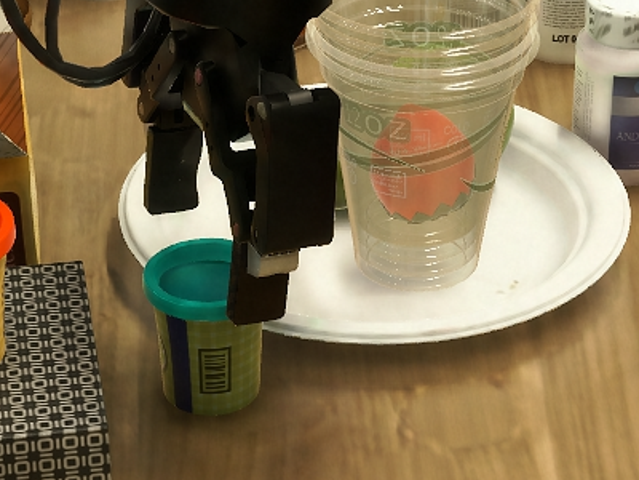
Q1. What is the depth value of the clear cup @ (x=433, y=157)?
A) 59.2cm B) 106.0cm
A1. B

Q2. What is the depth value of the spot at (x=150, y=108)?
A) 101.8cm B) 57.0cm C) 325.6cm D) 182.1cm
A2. A

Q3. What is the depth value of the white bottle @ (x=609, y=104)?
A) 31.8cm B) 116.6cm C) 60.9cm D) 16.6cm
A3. B

